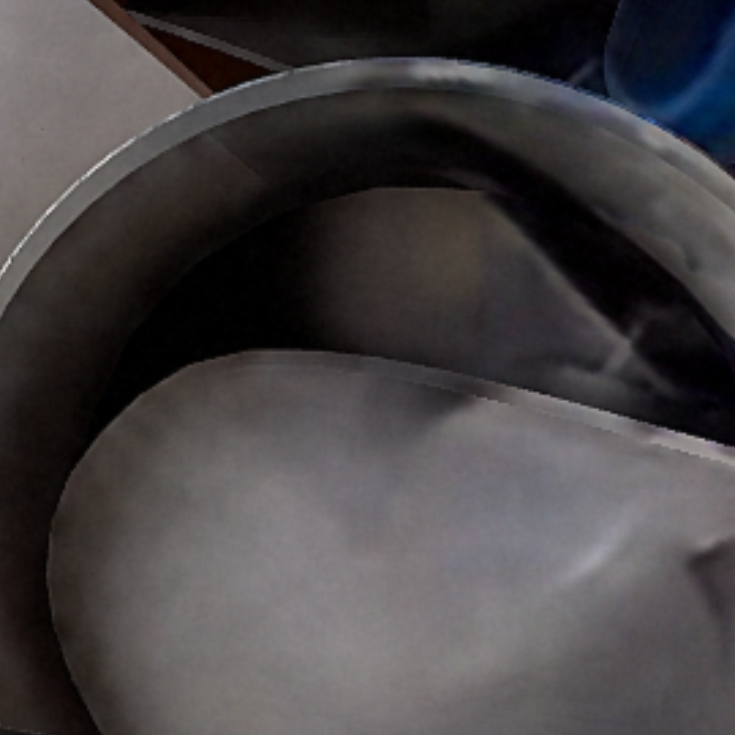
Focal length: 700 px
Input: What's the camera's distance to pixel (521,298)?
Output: About 0.216 m.
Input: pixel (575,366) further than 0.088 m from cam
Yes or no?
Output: Yes.
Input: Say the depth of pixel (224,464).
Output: About 0.189 m.
